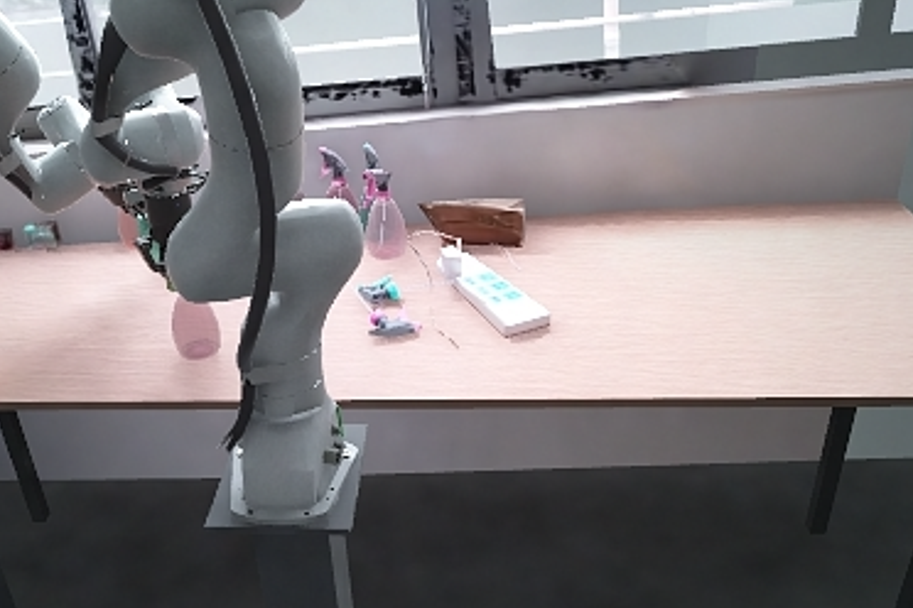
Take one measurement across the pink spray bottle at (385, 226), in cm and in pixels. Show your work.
Physical span ≈ 12.5 cm
Opposite edges: (385, 198), (385, 259)
Apparent span = 259 − 198 = 61 px
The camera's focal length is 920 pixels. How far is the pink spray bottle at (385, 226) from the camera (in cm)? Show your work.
Depth = focal length × physical span ÷ apparent span = 920 × 12.5 ÷ 61 = 188.5 cm
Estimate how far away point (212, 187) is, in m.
1.07
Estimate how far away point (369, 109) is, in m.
2.00
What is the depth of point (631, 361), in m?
1.50
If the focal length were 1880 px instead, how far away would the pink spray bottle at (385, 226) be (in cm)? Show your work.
Depth = focal length × physical span ÷ apparent span = 1880 × 12.5 ÷ 61 = 385.2 cm
